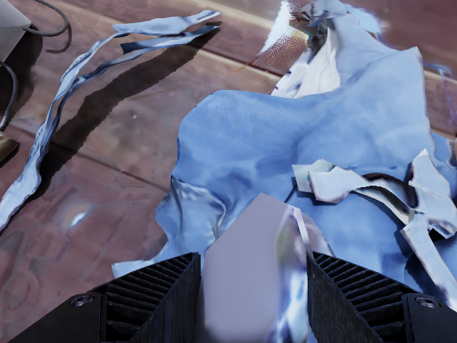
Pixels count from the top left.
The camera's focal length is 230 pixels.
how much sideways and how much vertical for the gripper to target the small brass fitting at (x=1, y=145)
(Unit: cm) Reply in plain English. Shift 21.9 centimetres left and 7.7 centimetres up.
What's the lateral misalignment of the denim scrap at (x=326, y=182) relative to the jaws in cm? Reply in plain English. Around 4.6 centimetres right.
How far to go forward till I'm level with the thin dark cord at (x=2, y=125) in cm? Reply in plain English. That'd be 9.8 centimetres.
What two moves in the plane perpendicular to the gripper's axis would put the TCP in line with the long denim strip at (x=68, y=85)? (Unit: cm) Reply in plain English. Go 14.4 centimetres left and 12.1 centimetres up.
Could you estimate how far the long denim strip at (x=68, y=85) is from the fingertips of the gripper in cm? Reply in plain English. I estimate 19.7 centimetres.
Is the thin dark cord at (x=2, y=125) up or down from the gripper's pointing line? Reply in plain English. Shift up.
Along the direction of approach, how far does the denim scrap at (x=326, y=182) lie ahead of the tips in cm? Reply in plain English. 2.9 centimetres forward.
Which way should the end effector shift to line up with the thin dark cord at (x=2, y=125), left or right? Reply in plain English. Confirmed: left.
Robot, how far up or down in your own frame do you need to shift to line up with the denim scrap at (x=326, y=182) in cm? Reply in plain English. Go 4.5 centimetres up.
